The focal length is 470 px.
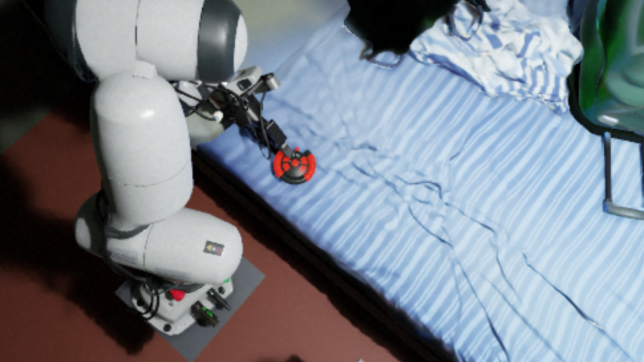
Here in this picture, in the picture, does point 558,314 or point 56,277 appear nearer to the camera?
point 558,314

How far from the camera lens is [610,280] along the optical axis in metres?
1.11

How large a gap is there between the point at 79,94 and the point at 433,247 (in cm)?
131.3

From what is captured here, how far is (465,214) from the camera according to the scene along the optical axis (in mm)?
1139

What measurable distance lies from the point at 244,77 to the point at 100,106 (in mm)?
523

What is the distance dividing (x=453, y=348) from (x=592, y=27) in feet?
2.93

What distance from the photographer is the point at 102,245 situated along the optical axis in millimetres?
658

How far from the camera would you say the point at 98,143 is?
51.8 centimetres

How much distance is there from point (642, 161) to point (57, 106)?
1810 millimetres

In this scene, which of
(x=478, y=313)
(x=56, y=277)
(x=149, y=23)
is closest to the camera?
(x=149, y=23)

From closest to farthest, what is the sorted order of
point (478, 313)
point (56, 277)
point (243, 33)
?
point (243, 33)
point (478, 313)
point (56, 277)

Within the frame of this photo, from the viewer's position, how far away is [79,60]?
0.51 m

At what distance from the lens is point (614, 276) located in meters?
1.11

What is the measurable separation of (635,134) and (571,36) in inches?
12.15

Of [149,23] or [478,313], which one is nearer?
[149,23]

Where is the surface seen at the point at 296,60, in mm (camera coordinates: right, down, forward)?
(-65, -313, 1210)

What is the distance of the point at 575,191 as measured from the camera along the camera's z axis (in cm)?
118.1

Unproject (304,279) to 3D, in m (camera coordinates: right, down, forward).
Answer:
(-0.055, 0.314, 1.494)

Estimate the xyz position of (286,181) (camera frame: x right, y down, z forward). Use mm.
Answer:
(-85, 0, 1109)

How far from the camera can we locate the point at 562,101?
1.23 meters

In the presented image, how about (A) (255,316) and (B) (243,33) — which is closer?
(B) (243,33)

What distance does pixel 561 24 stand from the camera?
4.093ft

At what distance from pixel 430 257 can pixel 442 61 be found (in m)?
0.52
